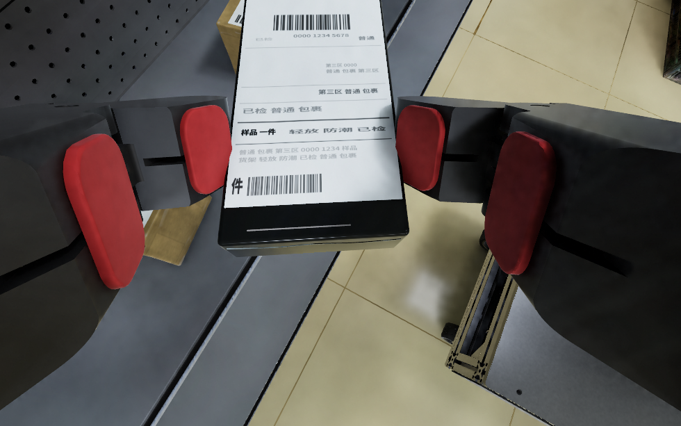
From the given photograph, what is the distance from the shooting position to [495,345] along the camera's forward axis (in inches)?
22.68

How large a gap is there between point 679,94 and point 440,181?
6.146 feet

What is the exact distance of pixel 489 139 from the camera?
116 mm

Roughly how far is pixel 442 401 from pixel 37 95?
109.0 cm

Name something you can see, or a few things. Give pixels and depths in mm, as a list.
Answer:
- flat black box (337,192): 136 mm

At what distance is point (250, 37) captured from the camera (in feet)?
0.55

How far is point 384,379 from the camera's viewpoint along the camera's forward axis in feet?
2.97

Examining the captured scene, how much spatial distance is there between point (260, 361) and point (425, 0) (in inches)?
52.11

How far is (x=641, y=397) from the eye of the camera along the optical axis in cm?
55.8

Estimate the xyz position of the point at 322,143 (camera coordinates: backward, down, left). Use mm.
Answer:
(-145, -33, 8)

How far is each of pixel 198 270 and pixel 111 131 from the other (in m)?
0.29

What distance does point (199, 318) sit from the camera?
1.124ft

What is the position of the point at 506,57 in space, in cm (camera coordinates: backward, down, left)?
(-129.1, -65.6, -70.3)

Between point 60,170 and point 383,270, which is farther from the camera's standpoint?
point 383,270

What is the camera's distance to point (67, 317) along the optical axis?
0.06m

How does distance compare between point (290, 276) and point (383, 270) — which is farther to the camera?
point (383, 270)

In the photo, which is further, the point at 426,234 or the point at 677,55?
the point at 677,55

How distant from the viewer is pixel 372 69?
0.534 ft
